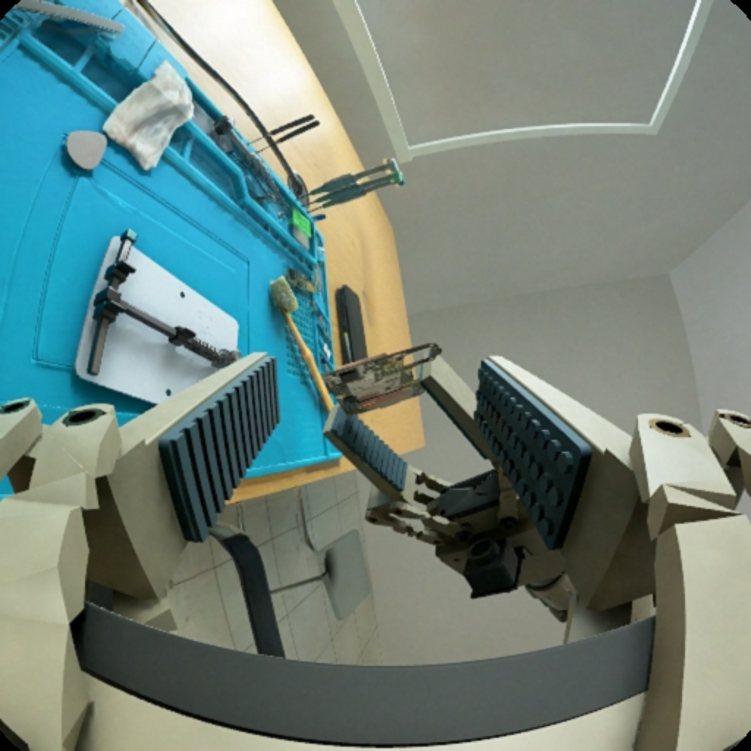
Question: Gripper fingertips — closer to the black cable @ (254, 116) or the pry pick @ (85, 143)? Use a full sentence.
Answer: For the black cable @ (254, 116) versus the pry pick @ (85, 143), the item nearer the tool tip is the pry pick.

Question: Looking at the image, does the white board holder @ (179, 336) sit to the right of the end effector? Return a boolean.
Answer: False

Question: For the white board holder @ (179, 336), give the up-or-down offset from the gripper's boresight in the wrist image. In mm, please. Use a full sentence.
Answer: Relative to where the jaws point in the wrist view, the white board holder @ (179, 336) is 4 mm up.

Question: Would a 100 mm advance of the TCP along its approach vector fall short of the white cloth @ (128, 121)? Return a boolean.
Answer: False

Question: What left/right and up/down correction puts the tall screwdriver @ (329, 195) dead ahead of the jaws? In mm, please. Use a full sentence.
Answer: The in-plane displacement between the gripper axis and the tall screwdriver @ (329, 195) amounts to 58 mm to the left and 128 mm up.

